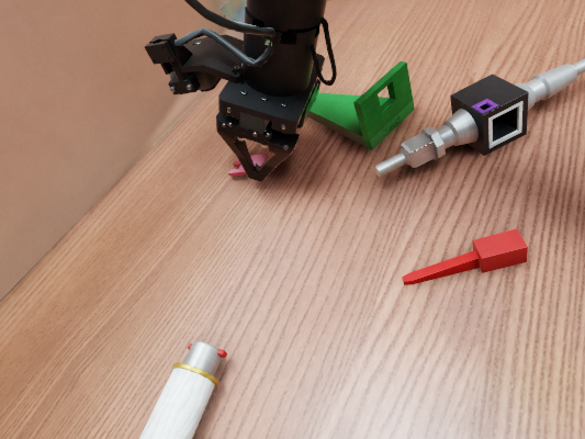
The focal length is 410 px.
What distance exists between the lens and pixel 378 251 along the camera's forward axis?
308 millimetres

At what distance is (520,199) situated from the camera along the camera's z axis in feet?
0.970

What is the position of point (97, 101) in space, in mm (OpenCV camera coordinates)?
(-229, -139, 490)

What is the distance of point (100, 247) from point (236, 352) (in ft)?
0.751

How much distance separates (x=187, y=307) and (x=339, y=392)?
149 mm

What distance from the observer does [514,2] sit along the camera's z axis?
0.488m

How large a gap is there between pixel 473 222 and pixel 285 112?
0.162 metres

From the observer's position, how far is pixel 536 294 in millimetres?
245

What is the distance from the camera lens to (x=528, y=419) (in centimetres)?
20.5

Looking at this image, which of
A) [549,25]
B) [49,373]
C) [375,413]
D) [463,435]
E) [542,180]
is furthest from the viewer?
[549,25]

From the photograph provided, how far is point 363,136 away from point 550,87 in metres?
0.155

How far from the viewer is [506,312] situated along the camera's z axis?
0.245m

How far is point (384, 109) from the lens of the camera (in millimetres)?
382

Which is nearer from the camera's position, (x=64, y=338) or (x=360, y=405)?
(x=360, y=405)

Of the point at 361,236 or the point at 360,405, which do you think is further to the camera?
the point at 361,236

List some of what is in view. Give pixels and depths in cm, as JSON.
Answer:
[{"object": "stand", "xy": [353, 114], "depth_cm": 42.2}, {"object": "wedge", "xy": [502, 251], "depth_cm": 25.4}, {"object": "shaft", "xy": [505, 117], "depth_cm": 33.8}]

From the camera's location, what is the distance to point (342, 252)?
32.0cm

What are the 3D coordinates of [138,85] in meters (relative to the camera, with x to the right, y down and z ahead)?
(-0.196, -0.172, 0.532)
